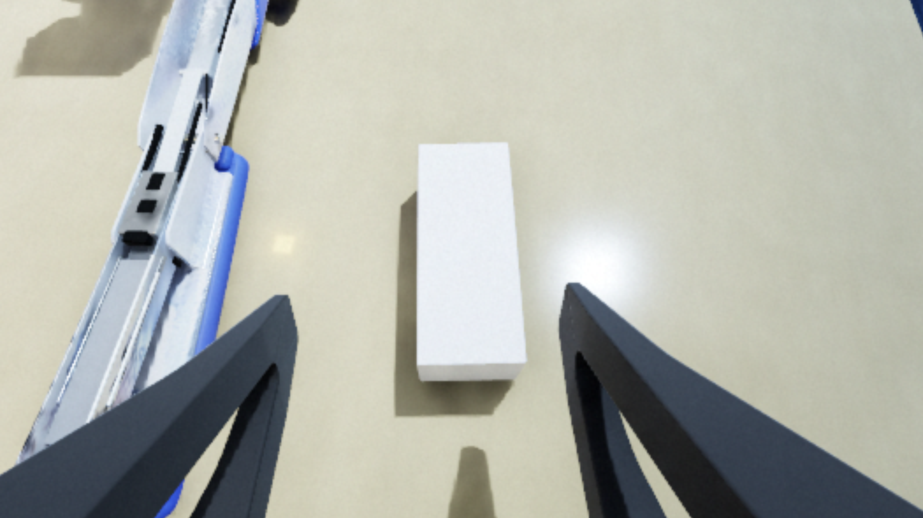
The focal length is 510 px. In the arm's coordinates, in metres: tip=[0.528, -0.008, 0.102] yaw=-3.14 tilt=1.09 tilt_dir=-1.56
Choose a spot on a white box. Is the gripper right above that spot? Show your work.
White box: pixel (459, 230)
Spot straight below the gripper: (431, 344)
Error right in the picture ≈ 0.008 m
Error up in the picture ≈ 0.036 m
Picture right, in the arm's axes = (cos(yaw), sin(yaw)) = (cos(-3.14), sin(-3.14)) = (-1.000, -0.002)
Picture up, in the arm's axes = (-sin(yaw), cos(yaw)) = (0.002, -1.000)
Move = error right · picture right + error up · picture up = 0.008 · (-1.000, -0.002) + 0.036 · (0.002, -1.000) = (-0.008, -0.036) m
Target = tip + move = (0.528, -0.008) + (-0.008, -0.036) = (0.520, -0.044) m
Length of the move = √((-0.008)² + (-0.036)²) = 0.037 m
Lined up (within 0.02 m)? 0.037 ≥ 0.02, so no
